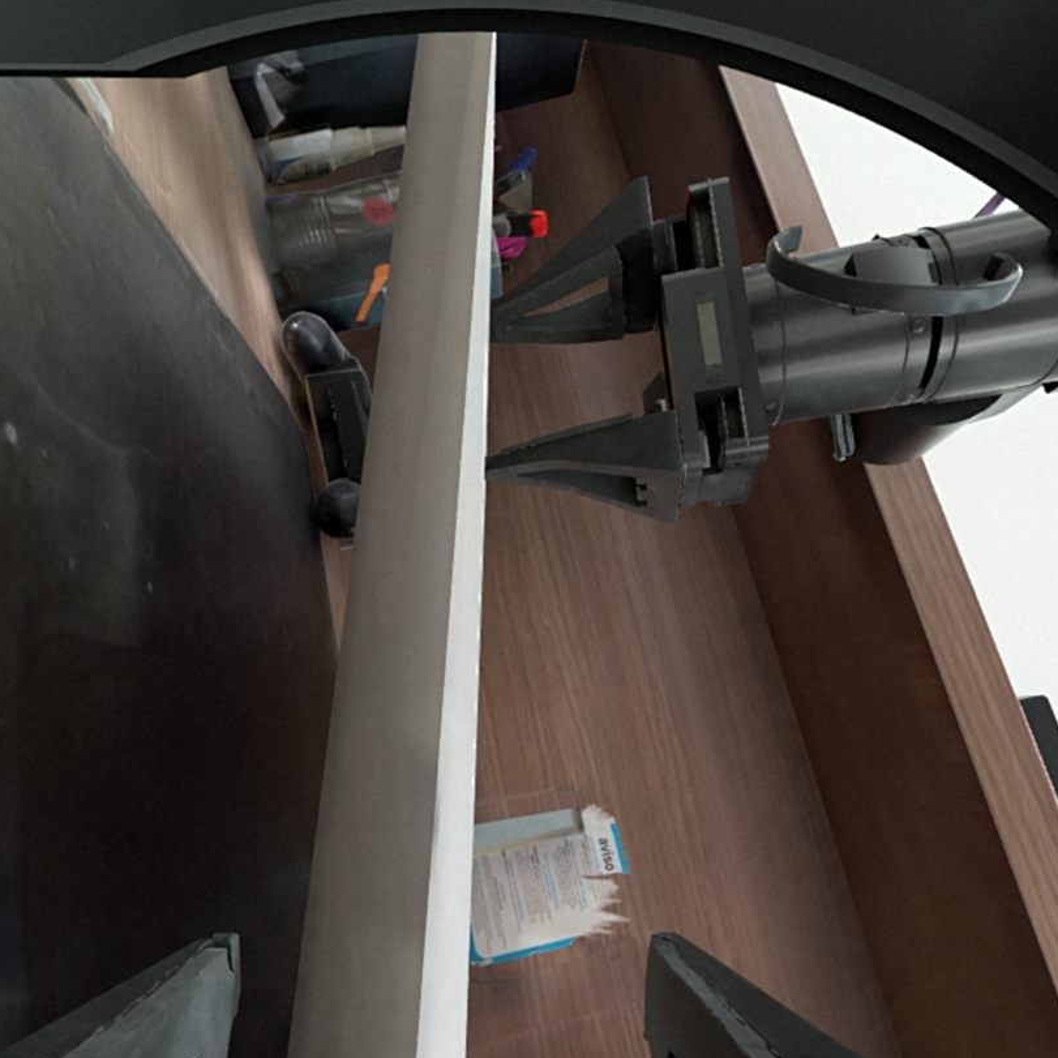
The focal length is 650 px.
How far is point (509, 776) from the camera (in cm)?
49.3
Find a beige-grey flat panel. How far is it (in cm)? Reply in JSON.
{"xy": [411, 787], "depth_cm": 9.3}
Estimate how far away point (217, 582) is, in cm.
22.7
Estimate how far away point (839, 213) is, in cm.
62.9
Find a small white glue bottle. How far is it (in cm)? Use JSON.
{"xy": [304, 154], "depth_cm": 47.5}
